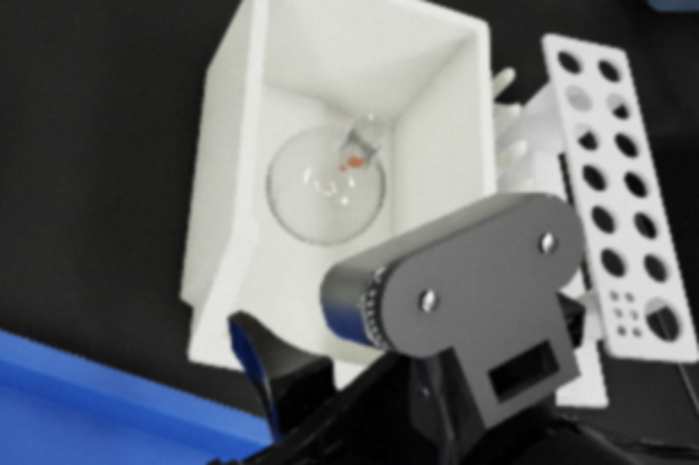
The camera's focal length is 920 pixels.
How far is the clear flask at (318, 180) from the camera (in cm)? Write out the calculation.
Real span ≈ 7.4 cm
Opposite edges: (283, 145), (367, 228)
Span in the image = sqrt((367 - 283)^2 + (228 - 145)^2) = 118 px
Distance from the camera = focal length * real span / span in the image = 920 * 7.4 / 118 = 57.7 cm
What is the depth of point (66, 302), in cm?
53.8
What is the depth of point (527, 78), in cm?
75.6
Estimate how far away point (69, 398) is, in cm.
50.4
